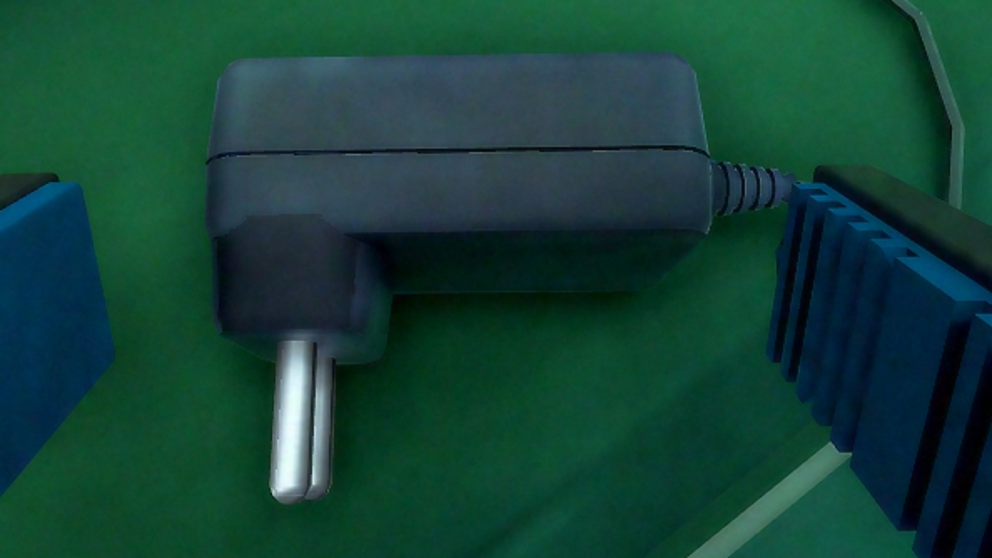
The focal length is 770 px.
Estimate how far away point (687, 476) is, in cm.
11.4
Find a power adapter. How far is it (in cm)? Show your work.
Location: (314, 229)
Opposite edges: (212, 320), (637, 51)
Size in the image = sqrt((637 - 212)**2 + (320 - 51)**2) = 503 px
Actual size ~ 6.1 cm
Distance from the camera = focal length * actual size / size in the image = 770 * 6.1 / 503 = 9.3 cm
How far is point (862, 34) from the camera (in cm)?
13.4
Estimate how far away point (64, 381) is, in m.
0.08
